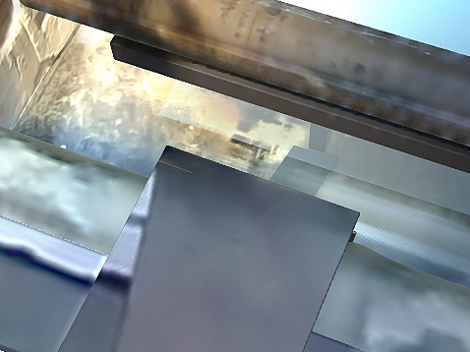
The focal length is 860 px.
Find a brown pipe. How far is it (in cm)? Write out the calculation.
Pixel: (379, 79)
Edge pixels: (269, 83), (294, 5)
Span in the image = √((294 − 269)² + (83 − 5)²) = 82 px
Real span ≈ 7.5 cm
Distance = focal length × real span ÷ span in the image = 860 × 7.5 ÷ 82 = 78.7 cm
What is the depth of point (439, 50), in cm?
77.7
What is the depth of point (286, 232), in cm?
40.2
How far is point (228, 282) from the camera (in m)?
0.39
